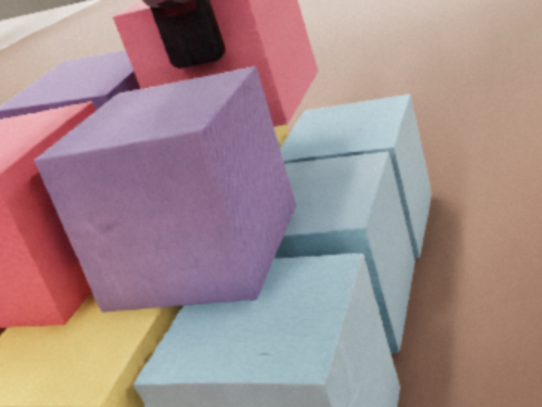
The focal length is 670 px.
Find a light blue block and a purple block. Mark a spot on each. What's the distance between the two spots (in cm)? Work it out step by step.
Light blue block: pixel (352, 122), depth ≈ 33.2 cm
Purple block: pixel (149, 170), depth ≈ 20.5 cm
Gap across the image ≈ 7.3 cm
Depth gap = 33.2 − 20.5 = 12.7 cm
Total distance = √(gap across the image² + depth gap²) = √(7.3² + 12.7²) = 14.6 cm
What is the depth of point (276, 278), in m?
0.226
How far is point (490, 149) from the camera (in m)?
0.396
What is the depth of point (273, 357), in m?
0.190
